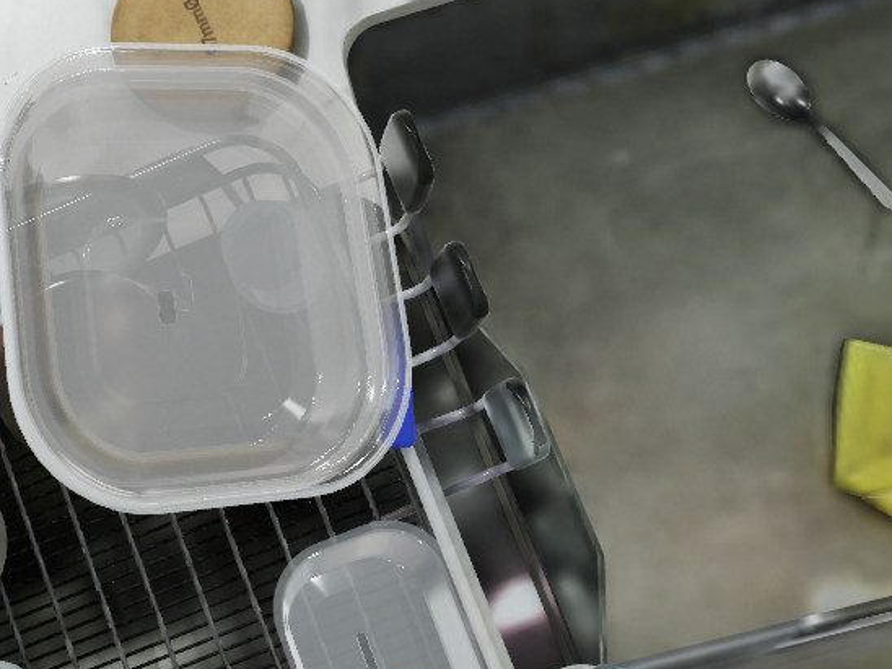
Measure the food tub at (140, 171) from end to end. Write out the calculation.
Real size ≈ 17.4 cm
Endpoints: (173, 43), (224, 505)
Apparent size = √((224 − 173)² + (505 − 43)²) = 465 px
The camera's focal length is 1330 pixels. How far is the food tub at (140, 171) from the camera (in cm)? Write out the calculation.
Depth = focal length × real size / apparent size = 1330 × 17.4 / 465 = 49.8 cm
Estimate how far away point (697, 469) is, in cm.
87.6
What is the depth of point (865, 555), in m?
0.853
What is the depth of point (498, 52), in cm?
83.3
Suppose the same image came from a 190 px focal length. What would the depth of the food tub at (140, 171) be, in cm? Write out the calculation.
Depth = focal length × real size / apparent size = 190 × 17.4 / 465 = 7.1 cm
